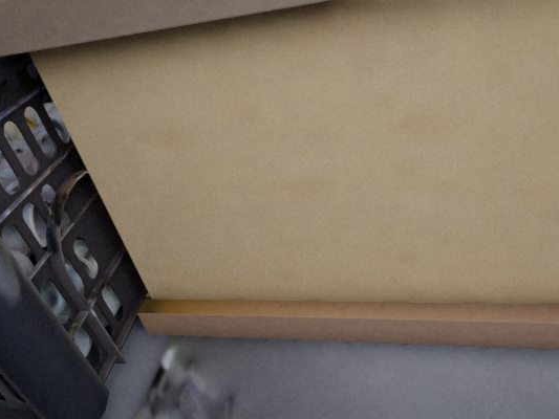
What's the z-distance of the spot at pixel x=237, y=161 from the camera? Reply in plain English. It's about 26.3 cm away.
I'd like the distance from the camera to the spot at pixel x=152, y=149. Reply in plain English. It's about 26.9 cm away.
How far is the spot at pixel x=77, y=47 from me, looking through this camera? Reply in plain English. Estimated at 23.7 cm.
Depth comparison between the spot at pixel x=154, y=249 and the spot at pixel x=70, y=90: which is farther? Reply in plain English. The more distant is the spot at pixel x=154, y=249.
